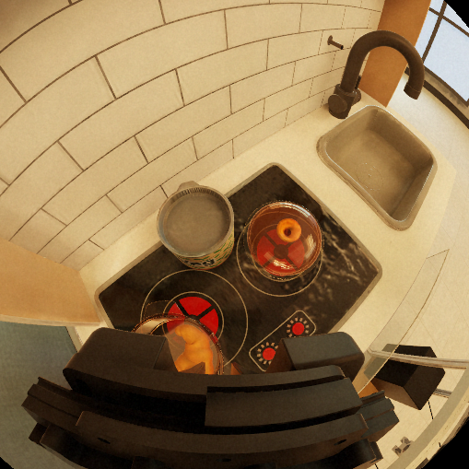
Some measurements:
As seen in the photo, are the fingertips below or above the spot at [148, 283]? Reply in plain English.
In the photo, the fingertips are below the spot at [148, 283].
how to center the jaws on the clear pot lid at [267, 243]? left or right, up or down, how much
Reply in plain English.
Move 1.8 in right and 2.5 in up.
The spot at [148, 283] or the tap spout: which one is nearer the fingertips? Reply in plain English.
It's the spot at [148, 283].
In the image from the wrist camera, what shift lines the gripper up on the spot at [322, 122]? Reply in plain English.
I'd say 6.4 in right and 8.6 in up.
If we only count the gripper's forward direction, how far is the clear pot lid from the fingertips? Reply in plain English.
Close to 3.6 in.
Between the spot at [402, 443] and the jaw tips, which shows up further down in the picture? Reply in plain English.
In the picture, the spot at [402, 443] appears further down.
